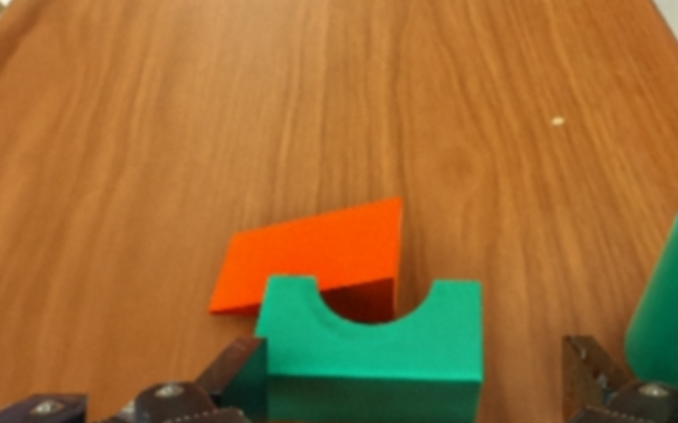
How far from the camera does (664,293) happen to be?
16.1 cm

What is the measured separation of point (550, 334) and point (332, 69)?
0.155 meters

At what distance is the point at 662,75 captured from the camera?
0.276 meters

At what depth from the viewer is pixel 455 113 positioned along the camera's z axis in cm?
26.9

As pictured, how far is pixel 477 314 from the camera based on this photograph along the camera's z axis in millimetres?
175

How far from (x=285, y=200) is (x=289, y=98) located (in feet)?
0.191

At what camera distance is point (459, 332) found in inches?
6.77

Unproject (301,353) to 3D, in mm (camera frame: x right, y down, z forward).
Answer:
(-8, 35, 173)

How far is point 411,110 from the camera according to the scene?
272 millimetres

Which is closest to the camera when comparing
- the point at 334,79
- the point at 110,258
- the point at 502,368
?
the point at 502,368

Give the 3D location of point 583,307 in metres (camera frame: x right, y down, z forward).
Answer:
(0.080, 0.031, 0.206)

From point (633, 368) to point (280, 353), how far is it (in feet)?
0.338

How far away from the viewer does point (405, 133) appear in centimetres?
26.3

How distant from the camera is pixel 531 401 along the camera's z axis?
189 millimetres

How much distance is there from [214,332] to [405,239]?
0.069 meters

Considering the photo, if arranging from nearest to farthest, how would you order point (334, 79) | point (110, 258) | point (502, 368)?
point (502, 368)
point (110, 258)
point (334, 79)

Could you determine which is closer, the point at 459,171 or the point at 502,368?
the point at 502,368

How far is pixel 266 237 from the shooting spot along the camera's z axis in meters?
0.225

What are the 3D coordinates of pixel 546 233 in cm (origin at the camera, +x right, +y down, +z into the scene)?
(7.5, 0.8, 22.6)

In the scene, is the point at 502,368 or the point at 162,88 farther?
the point at 162,88

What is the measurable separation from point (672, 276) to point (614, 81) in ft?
0.484

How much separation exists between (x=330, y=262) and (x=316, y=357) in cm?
3.8

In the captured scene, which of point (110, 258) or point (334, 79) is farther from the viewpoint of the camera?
point (334, 79)
